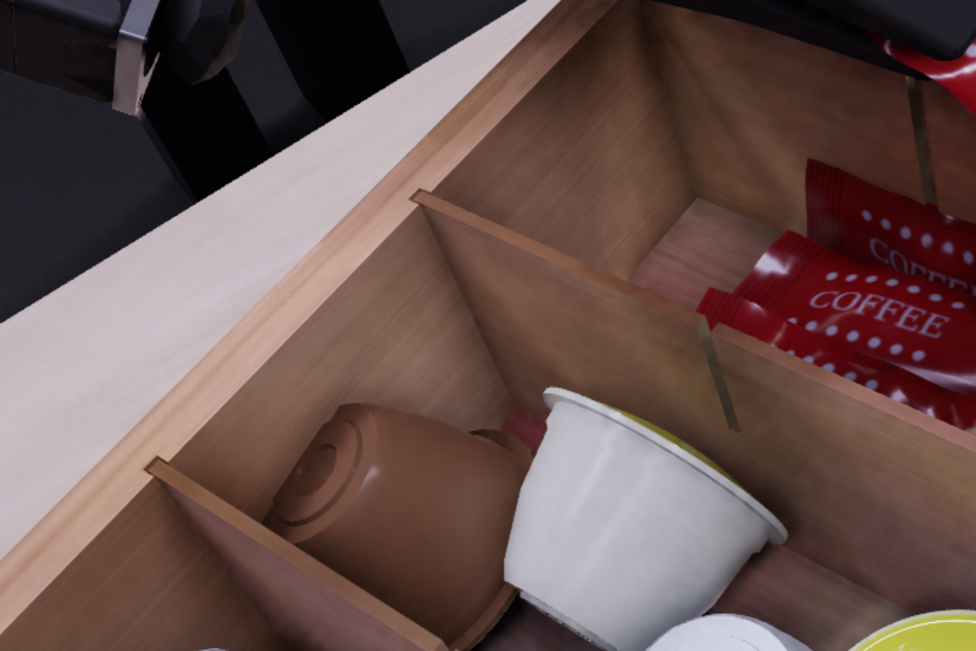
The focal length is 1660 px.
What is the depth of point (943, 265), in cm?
34.1
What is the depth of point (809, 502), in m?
0.305
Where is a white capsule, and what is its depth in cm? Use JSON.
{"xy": [618, 546], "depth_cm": 29.0}
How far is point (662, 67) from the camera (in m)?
0.366
